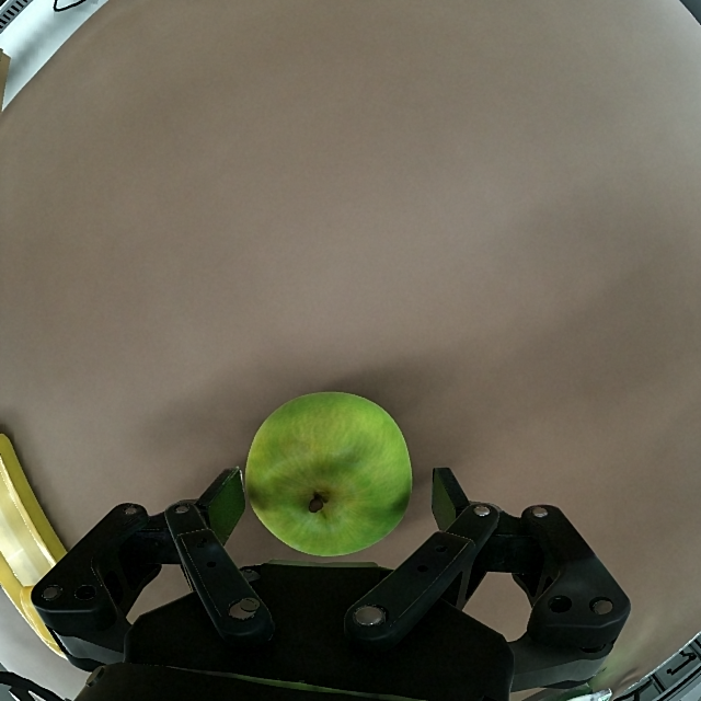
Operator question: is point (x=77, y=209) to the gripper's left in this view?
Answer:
Yep
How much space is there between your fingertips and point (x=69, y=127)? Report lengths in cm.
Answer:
approx 36.8 centimeters
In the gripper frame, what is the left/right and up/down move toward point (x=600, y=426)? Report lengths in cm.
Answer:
17.9 centimeters to the right and 0.5 centimeters up in the end effector's frame.
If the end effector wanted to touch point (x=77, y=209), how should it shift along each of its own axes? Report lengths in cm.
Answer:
Measured from the fingertips in the gripper's frame, point (x=77, y=209) lies 21.5 centimeters to the left, 17.0 centimeters up and 4.9 centimeters forward.
